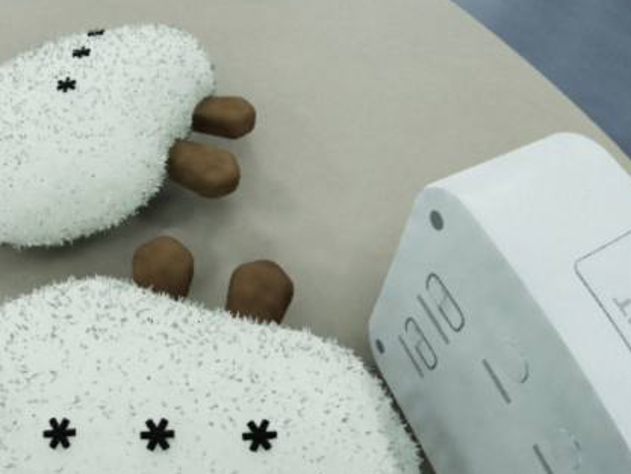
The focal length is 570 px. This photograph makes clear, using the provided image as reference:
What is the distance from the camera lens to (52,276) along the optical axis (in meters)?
0.16

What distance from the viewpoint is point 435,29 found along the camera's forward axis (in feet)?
0.96

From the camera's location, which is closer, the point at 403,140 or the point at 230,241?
the point at 230,241

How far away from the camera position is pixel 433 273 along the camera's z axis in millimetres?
116

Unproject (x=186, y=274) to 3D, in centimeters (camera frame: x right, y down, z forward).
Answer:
(-2.9, 0.9, 12.9)

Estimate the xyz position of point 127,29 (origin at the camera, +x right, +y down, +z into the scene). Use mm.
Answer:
(-60, -71, 176)

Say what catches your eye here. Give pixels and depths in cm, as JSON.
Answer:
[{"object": "white cloud plush toy", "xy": [192, 461], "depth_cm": 8.7}]

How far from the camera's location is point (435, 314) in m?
0.12

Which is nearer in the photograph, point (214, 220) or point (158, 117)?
point (158, 117)

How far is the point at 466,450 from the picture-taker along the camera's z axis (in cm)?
12.1

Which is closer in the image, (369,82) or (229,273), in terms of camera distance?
(229,273)

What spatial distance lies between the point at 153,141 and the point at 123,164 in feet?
0.04

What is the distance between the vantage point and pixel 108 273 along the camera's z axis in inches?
6.42

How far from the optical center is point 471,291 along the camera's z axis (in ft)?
0.35

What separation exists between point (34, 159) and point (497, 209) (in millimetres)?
111

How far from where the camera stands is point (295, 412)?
9.8 cm

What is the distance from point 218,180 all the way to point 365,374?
0.07 meters

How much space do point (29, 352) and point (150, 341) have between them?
0.93 inches
